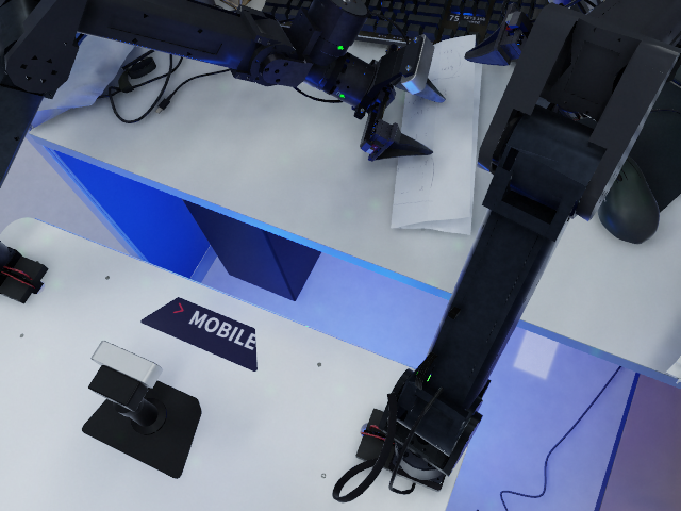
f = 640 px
### Compute the depth of point x=49, y=482 in camera coordinates. Use centimetres. Leave out the unit.
71.8

### I need the actual distance from point x=369, y=215 to point x=76, y=282, not the on-screen one. Use centimetres. Leave out the unit.
39.9

### What's the distance to point x=369, y=215 from the camera position? Use centimetres. Leave out the unit.
84.6

### Based on this photo, what's the distance between point x=49, y=482 and point x=102, y=401? Use centimetres. Leave out the unit.
10.2

### How far do you reckon point x=89, y=257 is from point x=210, y=389? Use centimetres. Leave out the unit.
26.4

### depth of point x=102, y=401
Use centimetres. Leave out the unit.
75.7

### Depth to point x=76, y=282, please. Use centimetres. Leave out the unit.
84.1

### Is it more than 100 cm from the camera to point x=89, y=257? (yes/no)
No

